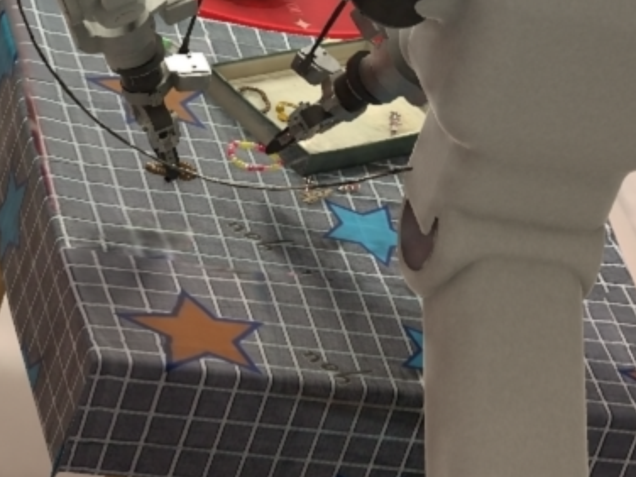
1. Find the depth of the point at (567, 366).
~4.13 m.
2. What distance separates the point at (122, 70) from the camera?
~4.34 m.
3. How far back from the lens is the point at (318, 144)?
~4.79 m.
